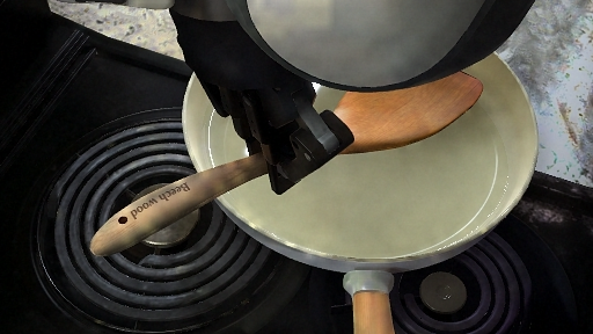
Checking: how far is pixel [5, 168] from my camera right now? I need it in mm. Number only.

709

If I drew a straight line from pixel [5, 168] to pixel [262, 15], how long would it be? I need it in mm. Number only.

526

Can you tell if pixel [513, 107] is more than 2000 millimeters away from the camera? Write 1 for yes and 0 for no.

0

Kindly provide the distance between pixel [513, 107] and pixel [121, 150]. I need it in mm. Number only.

337

